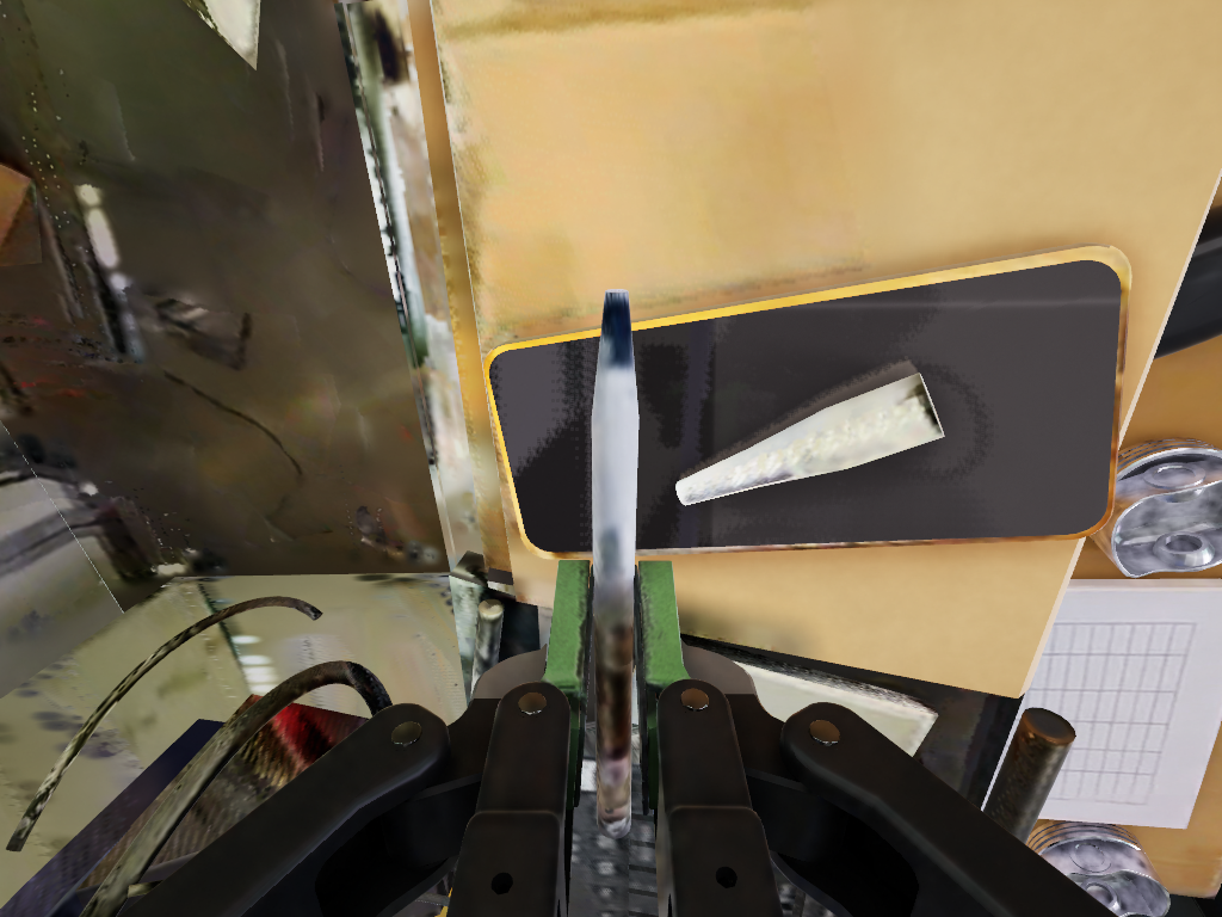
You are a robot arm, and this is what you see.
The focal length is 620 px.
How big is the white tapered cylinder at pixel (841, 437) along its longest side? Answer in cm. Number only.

7.5

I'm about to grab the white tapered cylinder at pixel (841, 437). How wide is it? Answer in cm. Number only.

1.5

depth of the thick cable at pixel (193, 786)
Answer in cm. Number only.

28.7

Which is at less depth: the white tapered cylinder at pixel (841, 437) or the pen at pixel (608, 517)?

pen

